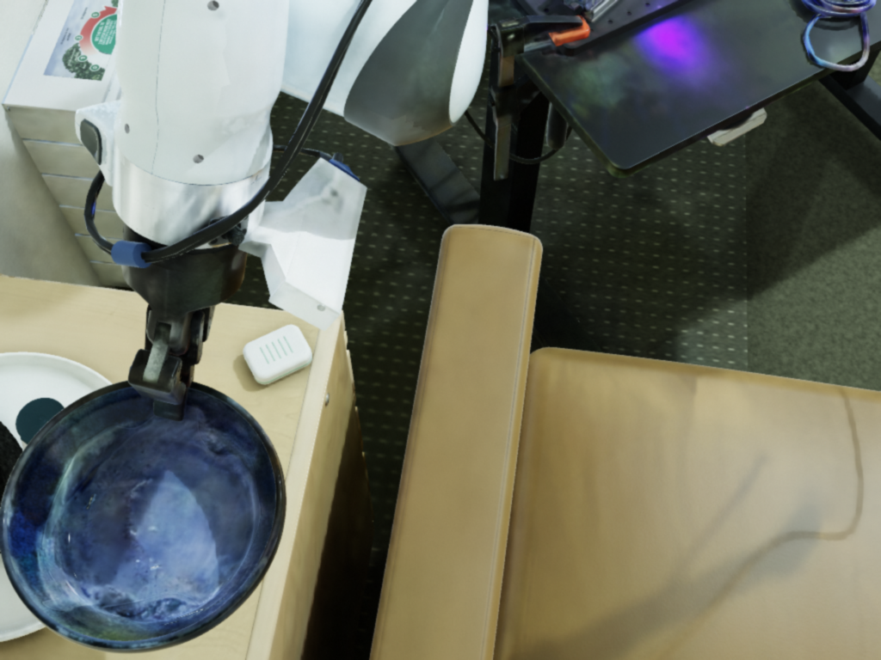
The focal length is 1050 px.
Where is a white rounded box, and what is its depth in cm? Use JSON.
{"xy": [285, 348], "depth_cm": 96.9}
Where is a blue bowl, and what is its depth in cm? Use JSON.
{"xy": [152, 537], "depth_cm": 73.4}
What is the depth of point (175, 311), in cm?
63.6
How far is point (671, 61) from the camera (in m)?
1.16
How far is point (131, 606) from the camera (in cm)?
70.7
